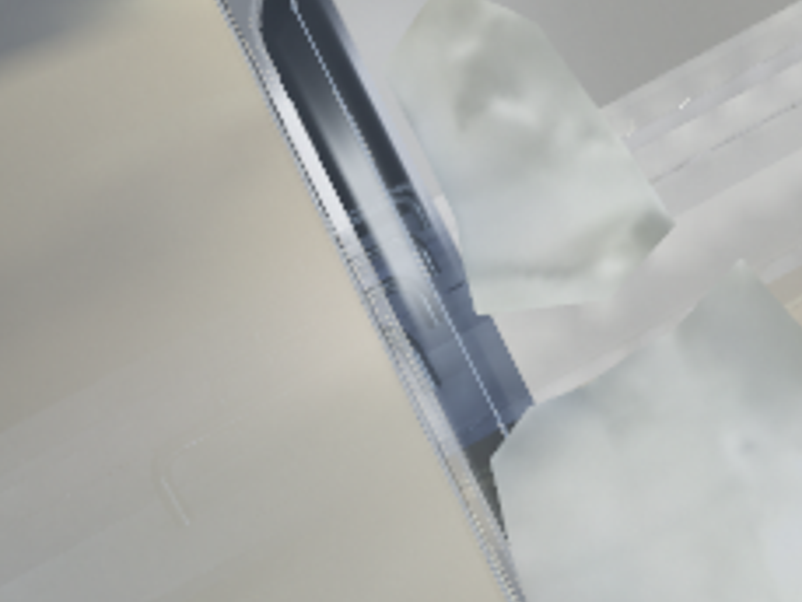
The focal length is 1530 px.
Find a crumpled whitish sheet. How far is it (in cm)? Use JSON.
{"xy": [551, 152], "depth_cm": 39.3}
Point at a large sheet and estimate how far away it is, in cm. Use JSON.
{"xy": [726, 523], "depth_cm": 37.7}
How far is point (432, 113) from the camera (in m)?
0.399
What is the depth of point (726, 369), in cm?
37.3
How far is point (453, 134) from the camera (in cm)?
39.7
